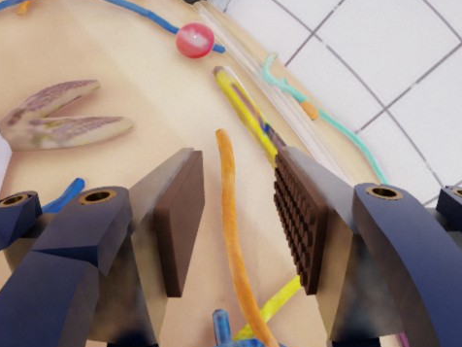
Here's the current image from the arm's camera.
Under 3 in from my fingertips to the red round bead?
No
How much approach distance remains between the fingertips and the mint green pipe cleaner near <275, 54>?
7.2 in
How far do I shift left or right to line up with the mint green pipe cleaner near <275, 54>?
1.4 in to the right
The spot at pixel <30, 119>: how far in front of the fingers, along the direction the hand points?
0.5 in
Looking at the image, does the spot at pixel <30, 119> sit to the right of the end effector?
No
